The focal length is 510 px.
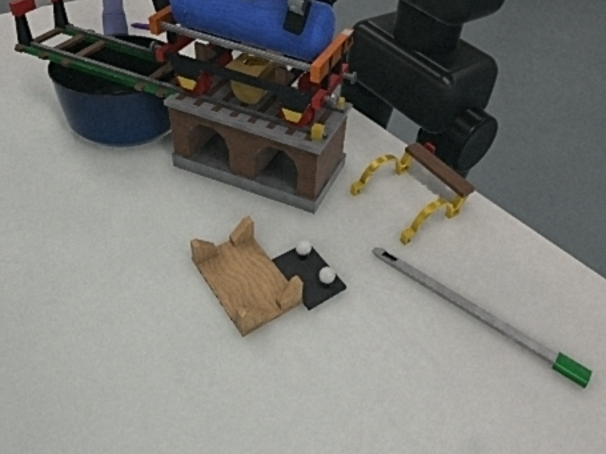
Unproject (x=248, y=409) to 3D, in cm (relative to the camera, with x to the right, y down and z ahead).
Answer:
(-4.3, 16.3, 50.8)

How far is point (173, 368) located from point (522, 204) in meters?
1.57

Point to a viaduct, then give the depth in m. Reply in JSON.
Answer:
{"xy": [268, 159], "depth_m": 0.702}

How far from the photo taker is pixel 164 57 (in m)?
0.62

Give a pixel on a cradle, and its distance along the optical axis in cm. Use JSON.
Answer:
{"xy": [259, 289], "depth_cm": 58.9}

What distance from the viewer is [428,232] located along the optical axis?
26.01 inches

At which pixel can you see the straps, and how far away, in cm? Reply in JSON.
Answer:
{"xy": [457, 185], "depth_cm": 66.1}

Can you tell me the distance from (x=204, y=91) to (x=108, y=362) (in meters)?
0.32

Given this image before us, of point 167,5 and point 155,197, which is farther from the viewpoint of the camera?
point 155,197

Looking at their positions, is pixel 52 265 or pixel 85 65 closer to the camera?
pixel 52 265

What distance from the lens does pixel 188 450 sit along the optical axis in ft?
1.59

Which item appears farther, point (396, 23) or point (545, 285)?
point (396, 23)

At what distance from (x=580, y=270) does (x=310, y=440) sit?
1.289 feet

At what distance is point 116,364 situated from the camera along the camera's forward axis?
1.764ft

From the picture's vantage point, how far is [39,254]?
623mm

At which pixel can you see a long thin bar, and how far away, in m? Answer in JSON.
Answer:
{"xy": [541, 352], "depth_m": 0.536}

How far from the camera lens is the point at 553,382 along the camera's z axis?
20.63 inches

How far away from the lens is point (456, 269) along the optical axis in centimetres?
62.0

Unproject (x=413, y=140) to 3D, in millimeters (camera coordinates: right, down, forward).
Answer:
(465, -357, 2015)

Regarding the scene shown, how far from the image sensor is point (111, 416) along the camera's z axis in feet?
1.66

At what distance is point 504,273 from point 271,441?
1.083 ft
